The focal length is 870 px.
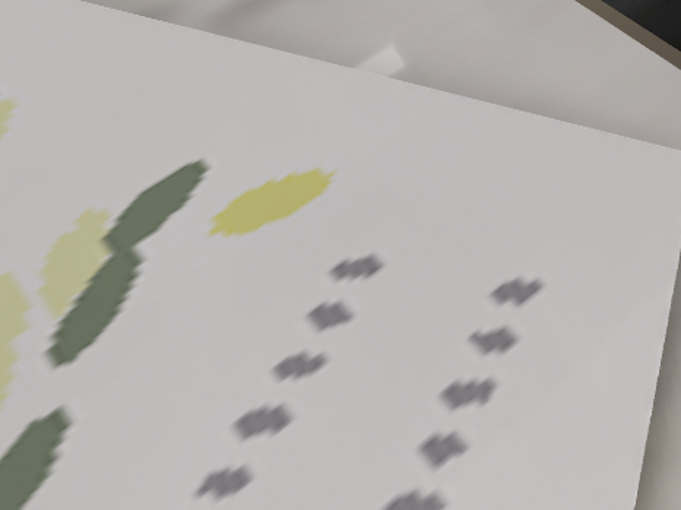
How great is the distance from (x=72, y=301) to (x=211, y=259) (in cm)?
2.9

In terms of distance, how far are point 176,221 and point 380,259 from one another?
0.148 feet

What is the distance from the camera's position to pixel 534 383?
158 mm

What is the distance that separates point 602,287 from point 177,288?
0.274 ft

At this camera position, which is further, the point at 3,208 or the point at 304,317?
the point at 3,208

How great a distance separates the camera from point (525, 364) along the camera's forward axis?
16.0 centimetres

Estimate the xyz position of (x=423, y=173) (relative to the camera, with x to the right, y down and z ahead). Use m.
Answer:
(0.018, -0.018, 0.185)

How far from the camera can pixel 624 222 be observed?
173mm

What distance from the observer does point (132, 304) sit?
6.97 inches

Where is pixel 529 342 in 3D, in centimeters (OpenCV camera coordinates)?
(3.5, 1.6, 16.2)

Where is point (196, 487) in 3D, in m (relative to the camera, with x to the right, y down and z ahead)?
(-0.025, 0.040, 0.156)

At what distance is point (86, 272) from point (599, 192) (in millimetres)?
107

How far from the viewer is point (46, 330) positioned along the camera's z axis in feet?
0.579

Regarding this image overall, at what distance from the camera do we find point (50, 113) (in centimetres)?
20.8

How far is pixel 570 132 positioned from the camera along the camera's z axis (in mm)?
186

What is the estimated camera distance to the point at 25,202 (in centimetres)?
19.5

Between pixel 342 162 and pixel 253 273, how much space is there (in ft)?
0.106

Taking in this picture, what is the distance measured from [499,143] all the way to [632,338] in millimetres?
52

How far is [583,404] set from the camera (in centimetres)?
15.4
